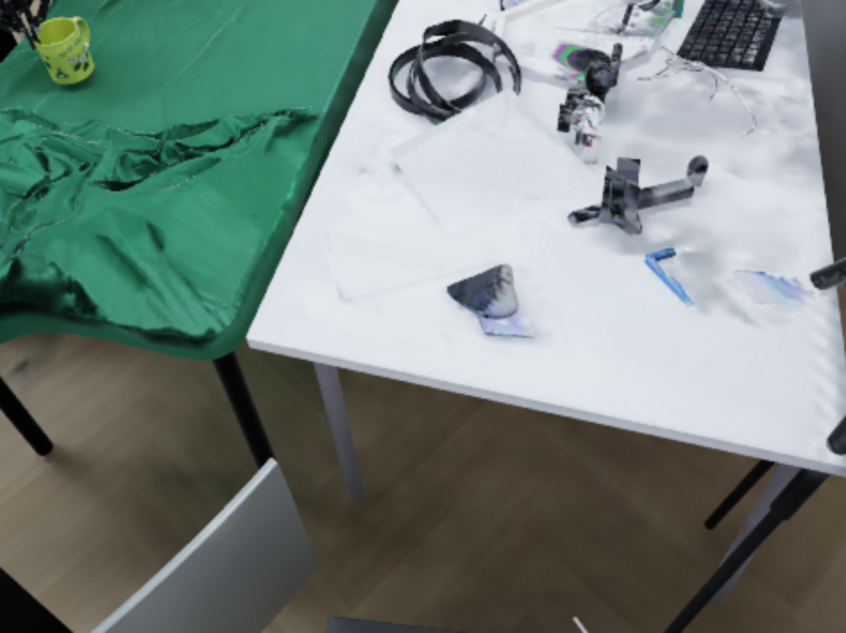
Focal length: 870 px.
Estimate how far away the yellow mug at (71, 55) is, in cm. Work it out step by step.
Real size ≈ 12.5 cm
Endpoints: (53, 19), (83, 80)
Size in the image = √((83 - 53)² + (80 - 19)²) = 68 px
Distance from the camera = focal length · real size / size in the image = 870 · 12.5 / 68 = 159.9 cm
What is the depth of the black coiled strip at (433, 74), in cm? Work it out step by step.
Real size ≈ 23.7 cm
Endpoints: (390, 90), (509, 48)
Size in the image = √((509 - 390)² + (90 - 48)²) = 126 px
Distance from the camera = focal length · real size / size in the image = 870 · 23.7 / 126 = 163.6 cm
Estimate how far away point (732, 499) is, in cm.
161.9
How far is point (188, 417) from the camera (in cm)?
202.1
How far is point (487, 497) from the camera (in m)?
1.834
